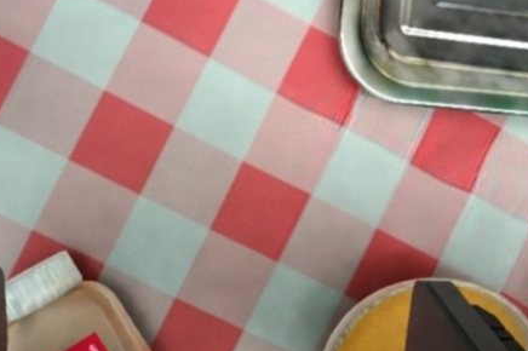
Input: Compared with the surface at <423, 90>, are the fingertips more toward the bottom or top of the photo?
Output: bottom
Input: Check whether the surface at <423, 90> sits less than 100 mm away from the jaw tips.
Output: no
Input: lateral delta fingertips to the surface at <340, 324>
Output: 59 mm to the right
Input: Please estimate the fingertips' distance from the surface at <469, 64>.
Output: 274 mm
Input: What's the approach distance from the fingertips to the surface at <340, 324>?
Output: 159 mm
